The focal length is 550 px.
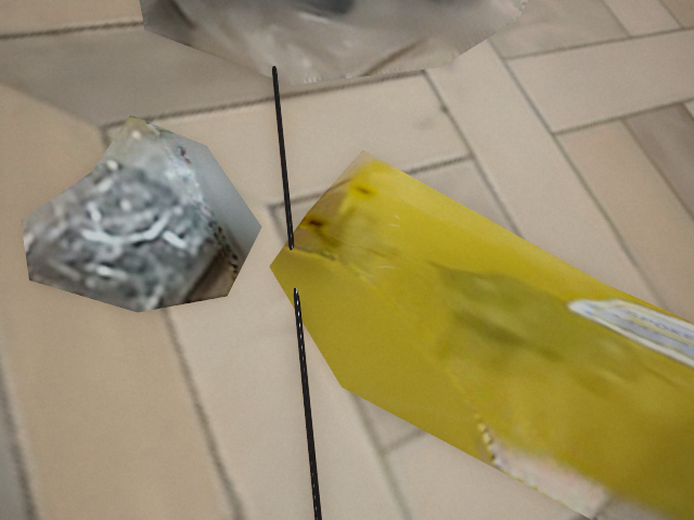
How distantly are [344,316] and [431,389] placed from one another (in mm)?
44

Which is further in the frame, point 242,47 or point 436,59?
point 436,59

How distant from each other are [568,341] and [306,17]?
198mm

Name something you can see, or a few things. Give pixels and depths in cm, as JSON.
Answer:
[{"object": "black spoke", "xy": [305, 375], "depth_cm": 20.6}, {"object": "yellow bag", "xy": [545, 398], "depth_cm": 21.5}]

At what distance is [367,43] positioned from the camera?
11.29 inches

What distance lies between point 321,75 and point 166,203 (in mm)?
113

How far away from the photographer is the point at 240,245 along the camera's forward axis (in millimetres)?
223

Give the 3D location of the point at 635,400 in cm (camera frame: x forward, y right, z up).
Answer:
(21.8, 11.6, -5.6)

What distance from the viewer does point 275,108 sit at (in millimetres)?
259

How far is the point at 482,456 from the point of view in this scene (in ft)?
0.697

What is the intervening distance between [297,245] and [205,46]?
115 mm

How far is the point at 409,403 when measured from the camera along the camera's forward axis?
0.211 m

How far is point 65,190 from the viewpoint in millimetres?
215

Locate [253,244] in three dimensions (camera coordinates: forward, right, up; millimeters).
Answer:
(227, -39, 7)

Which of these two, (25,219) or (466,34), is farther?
(466,34)

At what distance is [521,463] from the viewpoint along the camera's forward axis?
8.36 inches

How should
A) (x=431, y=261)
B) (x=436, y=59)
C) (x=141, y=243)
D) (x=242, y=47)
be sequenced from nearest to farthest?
(x=141, y=243)
(x=431, y=261)
(x=242, y=47)
(x=436, y=59)

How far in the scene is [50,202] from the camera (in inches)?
8.32
